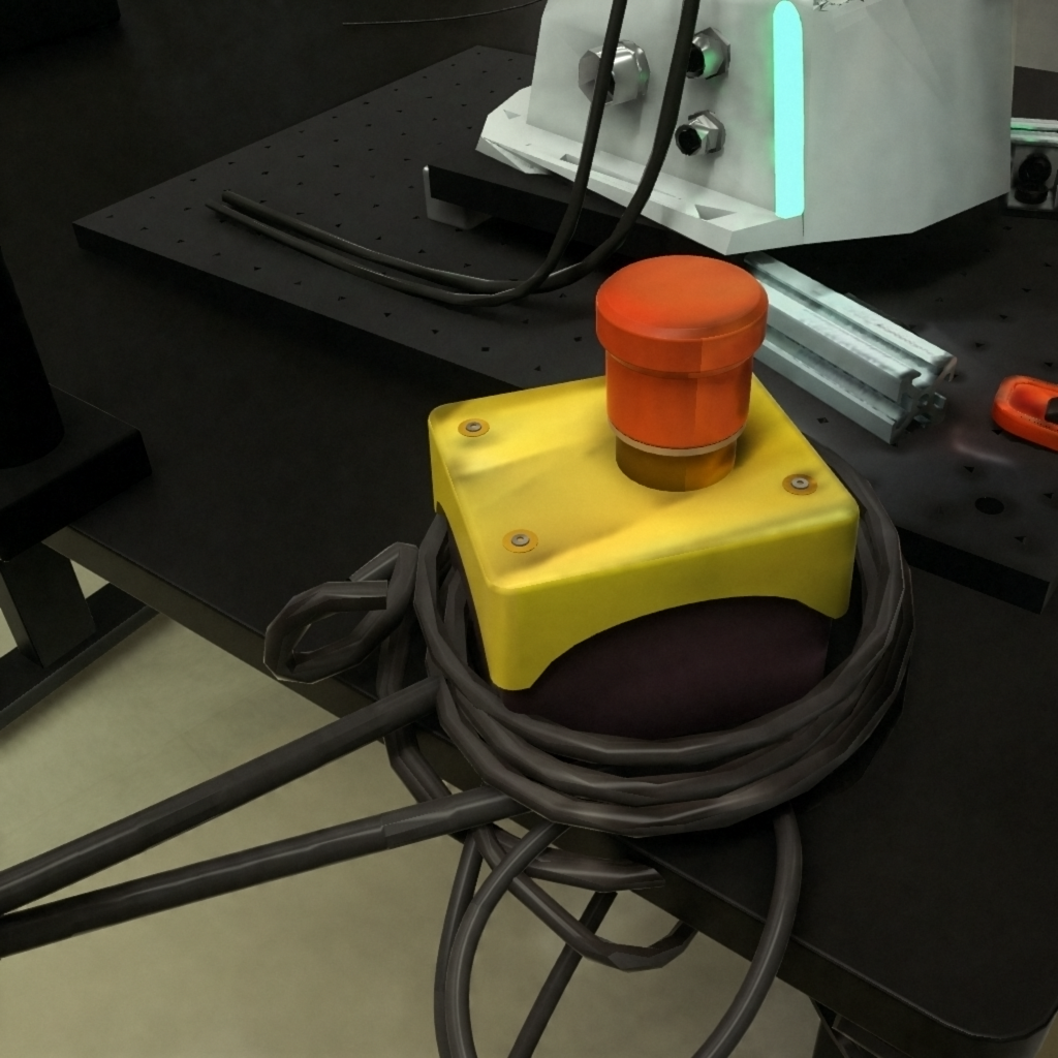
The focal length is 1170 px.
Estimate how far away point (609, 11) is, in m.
0.449
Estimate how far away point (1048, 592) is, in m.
0.337
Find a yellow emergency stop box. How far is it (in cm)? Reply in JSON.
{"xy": [565, 509], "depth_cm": 28.1}
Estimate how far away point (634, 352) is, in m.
0.260
